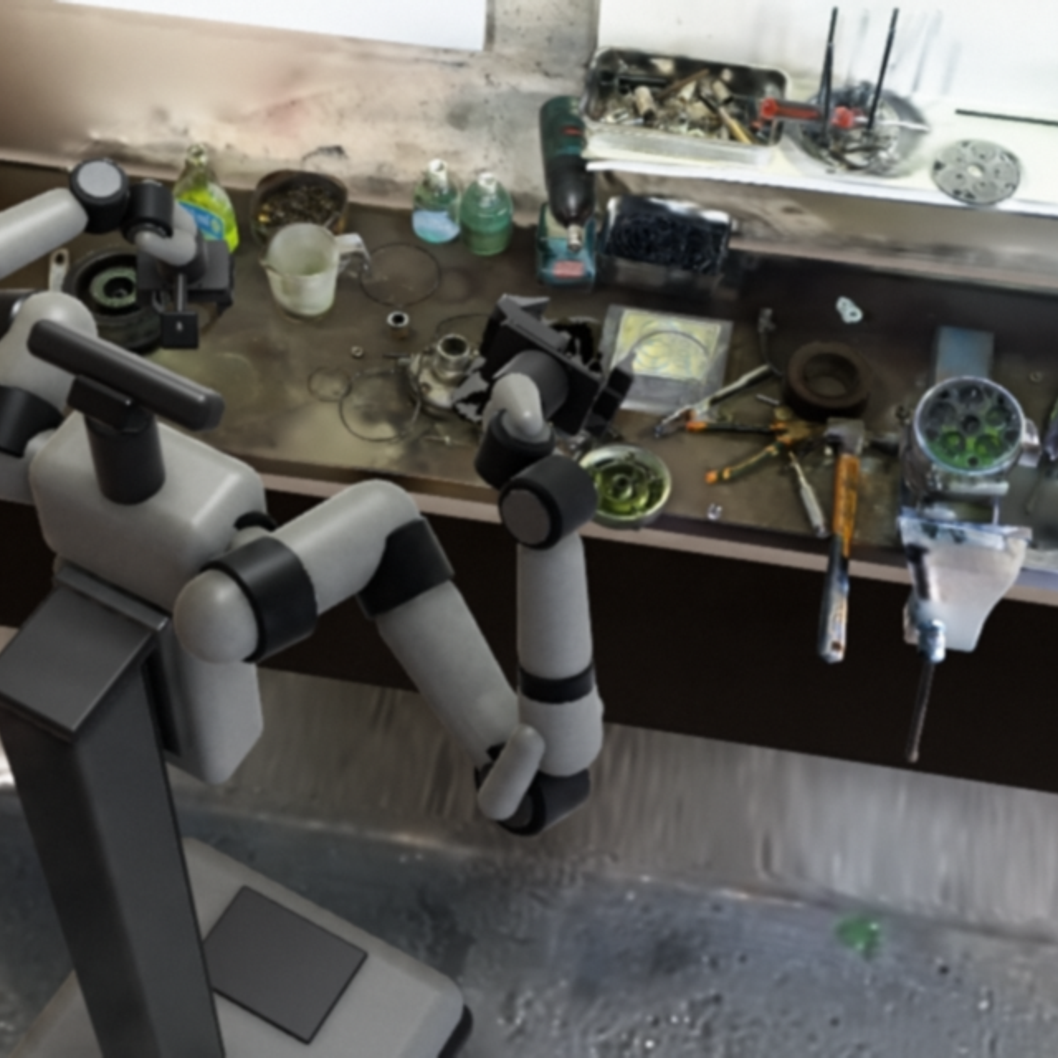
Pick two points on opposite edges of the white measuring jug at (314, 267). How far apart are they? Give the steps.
Physical span ≈ 12.0 cm
Opposite edges: (271, 284), (365, 248)
Span in pixels = √((365 - 271)² + (284 - 248)²) = 101 px
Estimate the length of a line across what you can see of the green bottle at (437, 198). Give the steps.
Physical span ≈ 10.5 cm
Opposite edges: (437, 158), (437, 240)
Span in pixels = 240 - 158 = 82 px
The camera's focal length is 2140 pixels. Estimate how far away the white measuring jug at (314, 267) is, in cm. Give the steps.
Depth = focal length × physical span / span in pixels = 2140 × 12.0 / 101 = 254.3 cm
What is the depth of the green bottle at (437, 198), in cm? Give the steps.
Depth = focal length × physical span / span in pixels = 2140 × 10.5 / 82 = 274.0 cm
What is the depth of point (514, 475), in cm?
174.3
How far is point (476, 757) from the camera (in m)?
1.871
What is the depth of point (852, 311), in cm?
259.1
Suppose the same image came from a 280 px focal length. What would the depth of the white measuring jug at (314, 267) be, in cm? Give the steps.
Depth = focal length × physical span / span in pixels = 280 × 12.0 / 101 = 33.3 cm
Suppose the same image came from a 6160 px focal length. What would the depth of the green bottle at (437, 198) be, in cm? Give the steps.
Depth = focal length × physical span / span in pixels = 6160 × 10.5 / 82 = 788.8 cm
